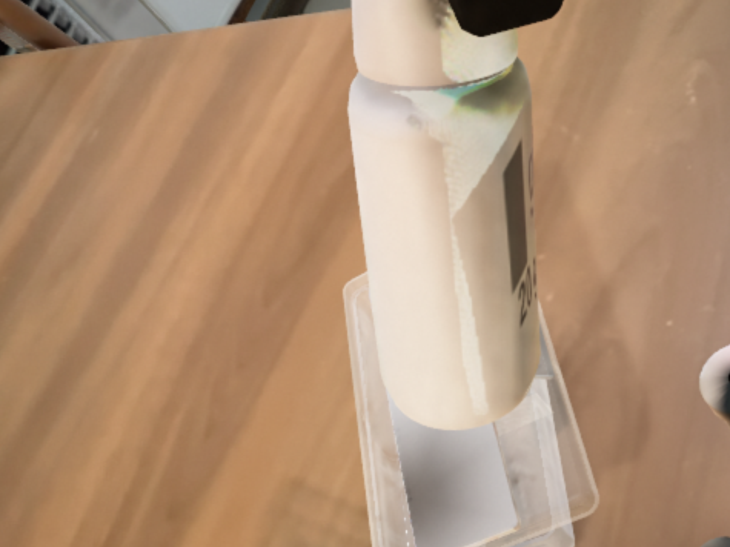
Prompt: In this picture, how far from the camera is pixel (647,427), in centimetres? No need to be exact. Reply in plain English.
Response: The z-distance from the camera to pixel (647,427) is 36 cm.

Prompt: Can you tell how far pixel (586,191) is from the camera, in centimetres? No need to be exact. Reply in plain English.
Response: Relative to the camera, pixel (586,191) sits at a depth of 43 cm.

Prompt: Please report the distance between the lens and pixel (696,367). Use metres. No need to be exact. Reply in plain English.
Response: The depth of pixel (696,367) is 0.36 m.

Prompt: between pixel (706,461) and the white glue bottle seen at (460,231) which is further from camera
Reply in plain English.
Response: Seen from the camera, of pixel (706,461) and the white glue bottle seen at (460,231) the further one is pixel (706,461).

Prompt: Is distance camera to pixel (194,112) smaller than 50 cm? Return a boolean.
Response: false

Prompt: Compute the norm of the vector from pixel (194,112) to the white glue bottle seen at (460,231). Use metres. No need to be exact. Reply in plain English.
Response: Measured point to point, pixel (194,112) and the white glue bottle seen at (460,231) are 0.49 m apart.

